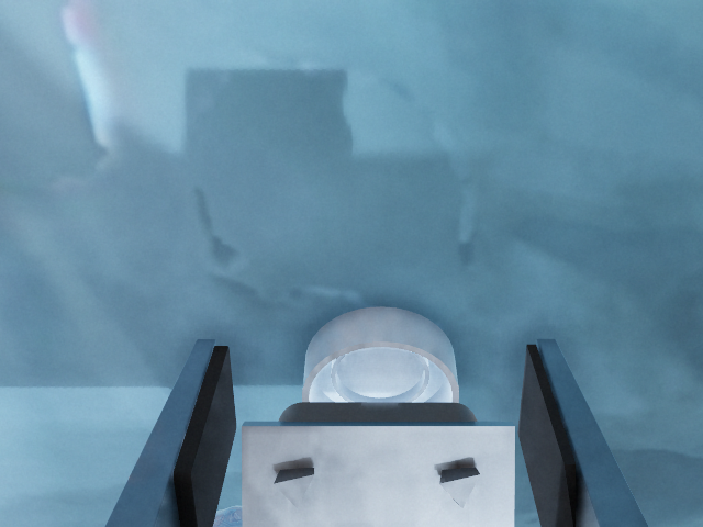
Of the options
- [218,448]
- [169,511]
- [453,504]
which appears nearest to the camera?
[453,504]

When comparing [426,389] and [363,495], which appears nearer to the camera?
[363,495]

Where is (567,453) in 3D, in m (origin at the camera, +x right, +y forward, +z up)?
(0.038, 0.139, -0.033)

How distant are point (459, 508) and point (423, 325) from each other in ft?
0.305

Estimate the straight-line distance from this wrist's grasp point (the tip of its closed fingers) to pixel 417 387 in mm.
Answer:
11

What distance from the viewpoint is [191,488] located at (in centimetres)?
13.9

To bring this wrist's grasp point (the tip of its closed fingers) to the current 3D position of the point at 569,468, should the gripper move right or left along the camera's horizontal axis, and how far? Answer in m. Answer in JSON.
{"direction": "right", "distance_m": 0.032}

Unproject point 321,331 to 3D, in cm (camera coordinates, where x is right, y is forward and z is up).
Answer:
(-0.7, 17.5, -1.5)

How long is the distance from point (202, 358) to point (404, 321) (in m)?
0.043

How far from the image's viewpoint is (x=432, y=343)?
16.8 centimetres

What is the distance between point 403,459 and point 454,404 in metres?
0.017

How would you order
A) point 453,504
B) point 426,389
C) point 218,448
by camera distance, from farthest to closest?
point 426,389 > point 218,448 > point 453,504

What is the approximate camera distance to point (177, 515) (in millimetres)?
140

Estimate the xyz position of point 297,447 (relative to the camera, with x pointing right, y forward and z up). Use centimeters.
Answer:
(-0.5, 7.9, -1.8)

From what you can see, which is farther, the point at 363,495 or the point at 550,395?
the point at 550,395

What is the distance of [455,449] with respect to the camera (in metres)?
0.078

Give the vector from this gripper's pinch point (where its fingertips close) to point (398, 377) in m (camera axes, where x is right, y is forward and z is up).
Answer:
(0.005, 0.005, 0.001)

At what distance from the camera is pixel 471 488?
77mm

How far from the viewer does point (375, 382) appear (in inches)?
7.26

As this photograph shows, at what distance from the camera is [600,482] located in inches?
5.20

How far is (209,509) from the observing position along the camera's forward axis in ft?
0.501

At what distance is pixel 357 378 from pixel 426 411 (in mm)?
93

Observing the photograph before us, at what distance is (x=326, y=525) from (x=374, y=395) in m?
0.108

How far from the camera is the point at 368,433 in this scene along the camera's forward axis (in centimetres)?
7.9

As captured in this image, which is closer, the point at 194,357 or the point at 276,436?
the point at 276,436

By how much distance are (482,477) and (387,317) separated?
0.299ft
